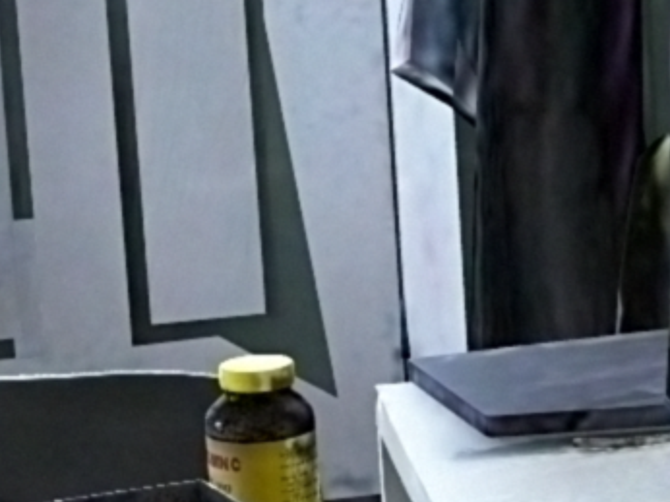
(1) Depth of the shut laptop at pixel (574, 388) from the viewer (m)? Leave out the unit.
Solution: 3.82
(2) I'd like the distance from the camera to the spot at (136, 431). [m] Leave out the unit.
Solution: 3.32
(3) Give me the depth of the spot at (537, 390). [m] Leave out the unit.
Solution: 3.82
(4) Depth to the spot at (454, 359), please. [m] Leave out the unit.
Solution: 3.97
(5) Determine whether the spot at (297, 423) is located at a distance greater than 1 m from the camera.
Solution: yes
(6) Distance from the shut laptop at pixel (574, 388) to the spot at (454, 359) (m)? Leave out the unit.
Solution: 0.19
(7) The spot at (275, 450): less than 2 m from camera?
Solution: no
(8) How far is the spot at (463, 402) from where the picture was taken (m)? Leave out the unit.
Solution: 3.80
